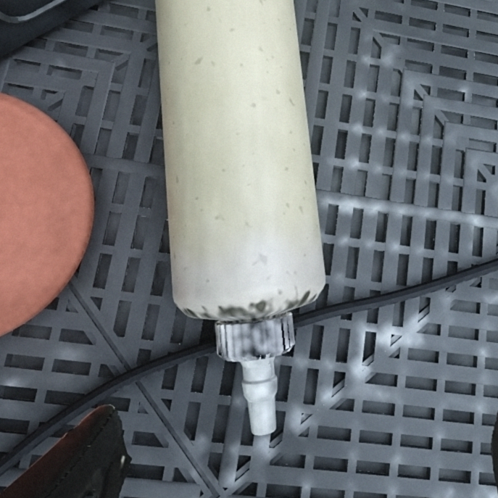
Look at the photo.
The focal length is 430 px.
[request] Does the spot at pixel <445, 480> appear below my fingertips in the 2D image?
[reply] Yes.
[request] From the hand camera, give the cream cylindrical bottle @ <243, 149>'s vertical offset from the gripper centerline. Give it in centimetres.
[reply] Up: 3.3 cm.
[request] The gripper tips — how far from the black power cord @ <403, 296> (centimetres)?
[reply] 12.5 cm.
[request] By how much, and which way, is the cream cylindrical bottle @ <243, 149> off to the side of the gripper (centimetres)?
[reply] Left: 2.4 cm.
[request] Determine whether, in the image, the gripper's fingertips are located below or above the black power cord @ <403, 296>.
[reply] Below.
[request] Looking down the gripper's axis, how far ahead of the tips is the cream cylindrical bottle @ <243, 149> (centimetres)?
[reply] 8.4 cm.
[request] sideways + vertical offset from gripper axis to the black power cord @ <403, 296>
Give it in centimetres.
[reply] Right: 4.5 cm, then down: 5.1 cm.
